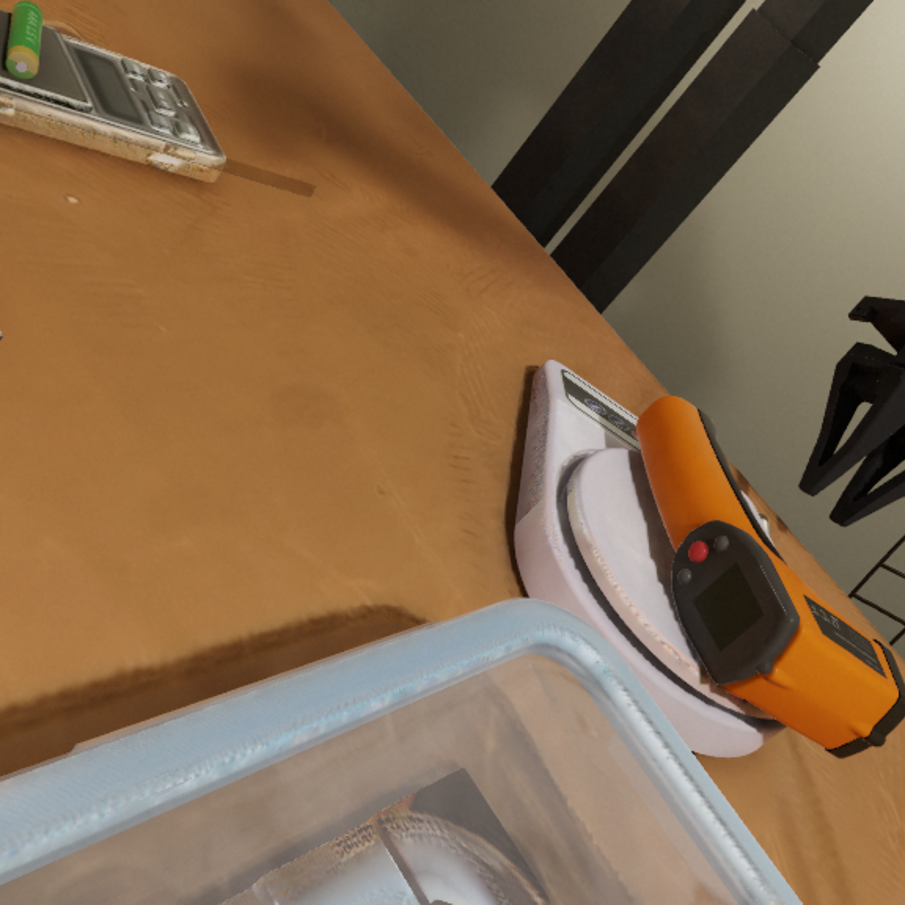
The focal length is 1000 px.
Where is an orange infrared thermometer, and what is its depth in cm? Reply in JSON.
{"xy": [734, 624], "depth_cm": 33.9}
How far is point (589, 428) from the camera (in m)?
0.449
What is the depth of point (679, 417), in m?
0.418
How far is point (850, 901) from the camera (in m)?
0.372
